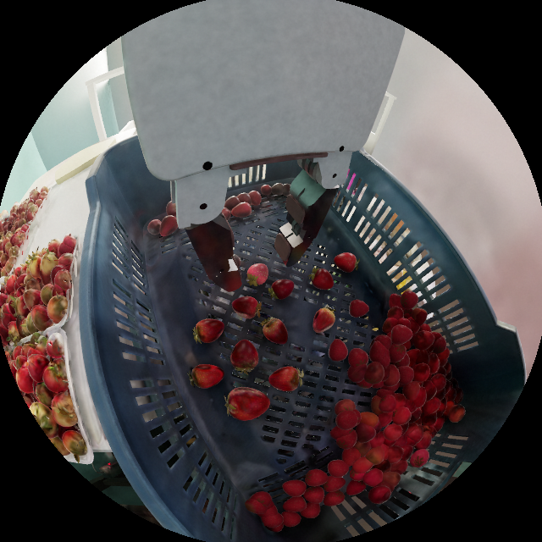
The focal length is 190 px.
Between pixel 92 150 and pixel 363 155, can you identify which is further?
pixel 92 150

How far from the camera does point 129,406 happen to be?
0.087m

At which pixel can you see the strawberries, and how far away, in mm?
[61,261], 138 mm

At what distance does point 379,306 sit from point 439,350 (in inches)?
5.02

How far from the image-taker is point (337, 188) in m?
0.157

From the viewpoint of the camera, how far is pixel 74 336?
0.432 ft

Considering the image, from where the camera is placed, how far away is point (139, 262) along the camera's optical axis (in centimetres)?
24.2

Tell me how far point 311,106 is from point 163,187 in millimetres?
303

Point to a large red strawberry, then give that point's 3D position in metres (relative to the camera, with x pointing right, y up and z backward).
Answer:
[248, 403], at (-0.024, -0.139, -0.168)

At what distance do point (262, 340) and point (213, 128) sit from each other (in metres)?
0.234

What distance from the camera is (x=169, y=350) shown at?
0.215 m

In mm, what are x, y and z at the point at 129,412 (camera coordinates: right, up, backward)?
(-100, -100, -82)

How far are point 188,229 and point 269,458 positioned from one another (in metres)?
0.271

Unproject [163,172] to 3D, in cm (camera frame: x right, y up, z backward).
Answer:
(-5.1, 4.7, -7.3)

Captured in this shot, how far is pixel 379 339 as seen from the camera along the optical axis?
214 mm

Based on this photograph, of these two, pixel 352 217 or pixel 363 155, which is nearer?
pixel 363 155

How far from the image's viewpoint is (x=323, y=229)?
34.0cm

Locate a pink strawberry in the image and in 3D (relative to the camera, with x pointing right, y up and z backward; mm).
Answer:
(261, 270), at (-13, 1, -257)

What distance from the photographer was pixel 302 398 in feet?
0.675

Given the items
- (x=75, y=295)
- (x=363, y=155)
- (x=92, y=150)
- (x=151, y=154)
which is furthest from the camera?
(x=92, y=150)
